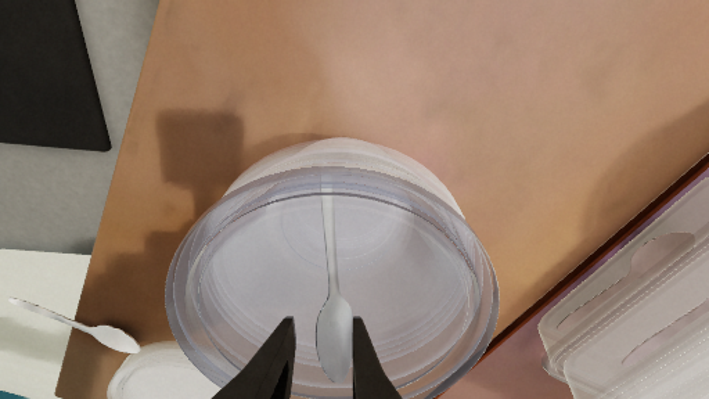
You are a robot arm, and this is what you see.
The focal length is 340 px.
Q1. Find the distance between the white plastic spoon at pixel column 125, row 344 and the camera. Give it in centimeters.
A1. 26.8

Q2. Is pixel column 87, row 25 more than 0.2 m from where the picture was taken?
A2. yes

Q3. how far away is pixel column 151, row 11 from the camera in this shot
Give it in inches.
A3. 10.5

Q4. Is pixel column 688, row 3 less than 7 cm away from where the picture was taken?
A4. no

